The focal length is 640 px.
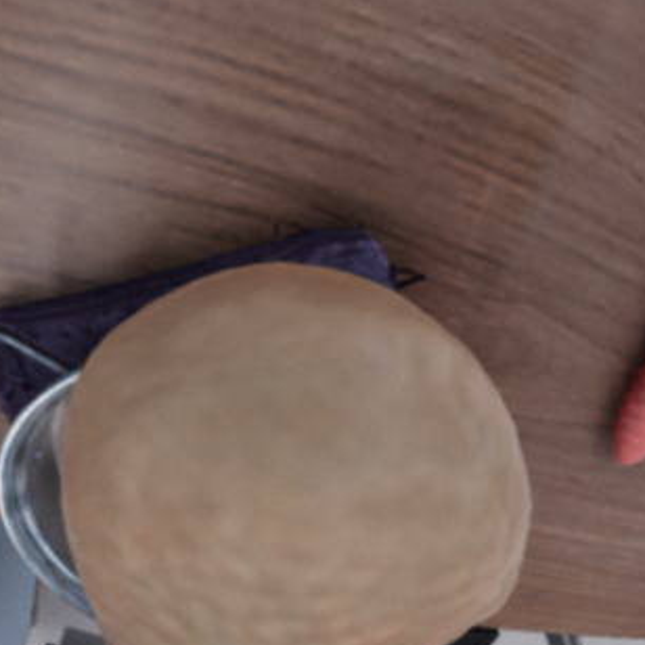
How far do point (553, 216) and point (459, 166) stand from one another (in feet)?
0.093

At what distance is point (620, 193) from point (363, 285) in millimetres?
118

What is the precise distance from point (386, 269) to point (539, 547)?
0.424 ft

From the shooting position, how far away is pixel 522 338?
6.65 inches

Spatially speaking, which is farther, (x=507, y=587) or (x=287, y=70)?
(x=287, y=70)

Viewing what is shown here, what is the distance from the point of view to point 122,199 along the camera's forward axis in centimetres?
14.7

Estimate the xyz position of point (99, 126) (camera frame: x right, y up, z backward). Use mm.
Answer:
(-51, 45, -138)

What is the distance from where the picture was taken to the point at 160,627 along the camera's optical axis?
0.053 m

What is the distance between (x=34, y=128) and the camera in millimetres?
137

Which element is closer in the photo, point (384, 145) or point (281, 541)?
point (281, 541)

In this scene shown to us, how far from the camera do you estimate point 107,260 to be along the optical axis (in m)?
0.154

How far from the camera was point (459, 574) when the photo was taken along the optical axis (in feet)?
0.164

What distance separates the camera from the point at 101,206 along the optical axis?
0.484 ft

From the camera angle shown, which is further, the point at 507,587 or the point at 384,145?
the point at 384,145

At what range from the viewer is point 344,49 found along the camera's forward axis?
5.20 inches

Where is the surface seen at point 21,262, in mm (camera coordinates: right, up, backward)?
(-78, 15, -154)

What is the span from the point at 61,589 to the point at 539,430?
142 millimetres

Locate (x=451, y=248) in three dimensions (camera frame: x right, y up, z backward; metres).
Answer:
(0.032, 0.018, -0.156)

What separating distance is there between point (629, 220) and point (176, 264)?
116 mm

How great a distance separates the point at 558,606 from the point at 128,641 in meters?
0.222

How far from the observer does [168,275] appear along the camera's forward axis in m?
0.147
